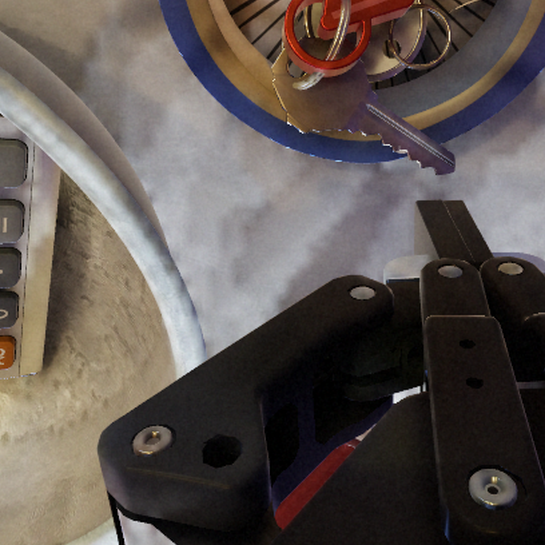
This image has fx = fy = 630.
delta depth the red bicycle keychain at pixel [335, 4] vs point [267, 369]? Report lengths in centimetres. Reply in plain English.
Estimated 3.4 cm.

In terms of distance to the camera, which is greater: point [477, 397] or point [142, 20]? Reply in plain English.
I'd go with point [142, 20].

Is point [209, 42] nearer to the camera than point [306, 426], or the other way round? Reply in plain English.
That's point [306, 426].

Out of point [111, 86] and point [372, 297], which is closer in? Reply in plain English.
It looks like point [372, 297] is nearer.

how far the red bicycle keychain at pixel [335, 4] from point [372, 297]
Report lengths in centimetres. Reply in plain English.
About 6.6 cm, straight-line.

